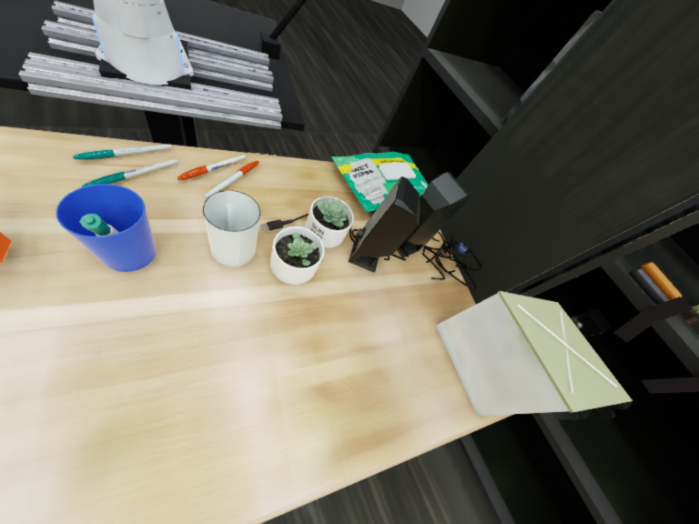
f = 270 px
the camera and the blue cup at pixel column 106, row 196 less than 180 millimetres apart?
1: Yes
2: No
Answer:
2
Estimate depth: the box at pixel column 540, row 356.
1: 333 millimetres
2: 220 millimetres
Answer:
1
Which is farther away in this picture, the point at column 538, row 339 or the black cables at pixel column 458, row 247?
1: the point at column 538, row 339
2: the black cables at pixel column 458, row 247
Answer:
2
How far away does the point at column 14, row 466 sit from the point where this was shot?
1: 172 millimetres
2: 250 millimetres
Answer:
2
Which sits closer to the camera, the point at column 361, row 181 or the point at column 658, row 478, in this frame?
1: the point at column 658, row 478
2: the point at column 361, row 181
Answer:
2
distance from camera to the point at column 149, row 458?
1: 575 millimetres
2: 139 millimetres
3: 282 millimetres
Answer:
3
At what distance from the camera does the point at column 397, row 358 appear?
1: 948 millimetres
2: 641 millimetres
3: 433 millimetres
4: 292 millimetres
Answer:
3
